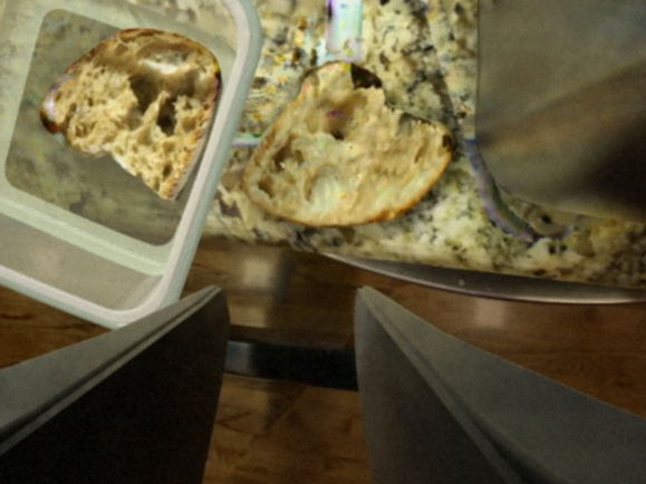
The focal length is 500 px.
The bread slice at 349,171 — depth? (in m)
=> about 0.263 metres
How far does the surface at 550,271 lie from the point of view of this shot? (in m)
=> about 0.271 metres
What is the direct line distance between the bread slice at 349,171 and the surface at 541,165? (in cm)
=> about 10.9 centimetres
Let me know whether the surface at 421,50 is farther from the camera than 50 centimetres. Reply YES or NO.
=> NO
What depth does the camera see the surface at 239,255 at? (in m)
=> about 1.219 metres
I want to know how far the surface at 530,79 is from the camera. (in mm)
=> about 172 millimetres
